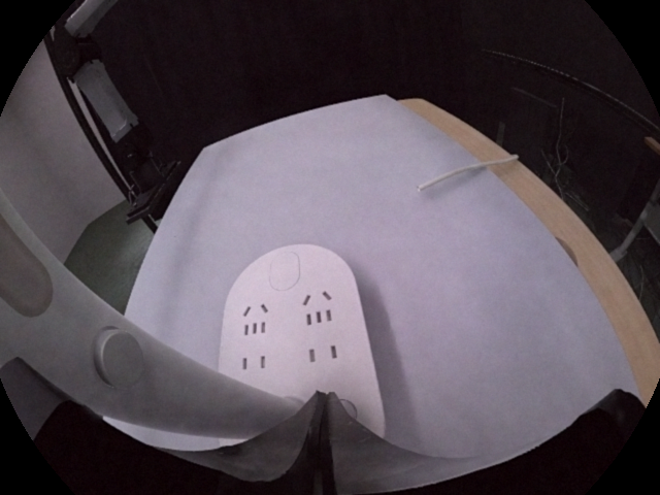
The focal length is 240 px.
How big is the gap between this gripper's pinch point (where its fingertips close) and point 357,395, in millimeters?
21

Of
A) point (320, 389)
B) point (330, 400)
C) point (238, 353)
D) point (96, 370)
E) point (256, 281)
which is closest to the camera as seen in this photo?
point (96, 370)

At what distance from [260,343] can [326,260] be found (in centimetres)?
7.3

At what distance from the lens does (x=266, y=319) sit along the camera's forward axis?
0.492 feet

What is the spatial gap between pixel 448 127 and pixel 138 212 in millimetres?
638

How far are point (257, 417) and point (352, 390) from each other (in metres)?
0.063

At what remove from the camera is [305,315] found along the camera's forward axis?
0.480 feet

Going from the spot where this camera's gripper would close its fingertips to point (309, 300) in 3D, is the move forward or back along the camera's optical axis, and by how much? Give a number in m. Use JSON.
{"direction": "forward", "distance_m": 0.053}

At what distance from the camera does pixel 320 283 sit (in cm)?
16.0

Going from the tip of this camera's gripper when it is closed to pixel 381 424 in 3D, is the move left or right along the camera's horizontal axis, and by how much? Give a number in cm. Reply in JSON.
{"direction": "right", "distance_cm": 2.7}

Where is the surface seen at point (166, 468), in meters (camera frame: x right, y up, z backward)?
(-0.026, -0.036, -0.021)

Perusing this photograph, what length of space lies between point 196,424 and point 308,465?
0.093 ft

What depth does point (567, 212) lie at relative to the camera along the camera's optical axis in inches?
7.93

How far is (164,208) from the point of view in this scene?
0.485 meters

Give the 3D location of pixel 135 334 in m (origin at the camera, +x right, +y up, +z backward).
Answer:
(-0.036, -0.016, -0.033)

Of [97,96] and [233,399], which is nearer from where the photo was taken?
[233,399]

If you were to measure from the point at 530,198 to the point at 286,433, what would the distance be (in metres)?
0.339

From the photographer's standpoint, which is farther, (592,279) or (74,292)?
(592,279)

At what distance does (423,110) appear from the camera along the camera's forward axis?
46.9 cm

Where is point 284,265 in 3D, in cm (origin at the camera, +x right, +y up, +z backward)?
(-3.4, -1.3, -17.7)

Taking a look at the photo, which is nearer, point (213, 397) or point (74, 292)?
point (74, 292)

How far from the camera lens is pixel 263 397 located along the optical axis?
0.235ft

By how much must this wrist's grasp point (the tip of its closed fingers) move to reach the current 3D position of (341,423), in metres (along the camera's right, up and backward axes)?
(0.006, 0.016, 0.042)

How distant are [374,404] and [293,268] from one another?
0.106 meters

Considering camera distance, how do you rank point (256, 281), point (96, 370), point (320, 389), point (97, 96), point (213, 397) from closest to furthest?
point (96, 370) < point (213, 397) < point (320, 389) < point (256, 281) < point (97, 96)

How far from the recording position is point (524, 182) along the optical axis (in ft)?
0.830

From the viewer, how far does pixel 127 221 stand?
39.3cm
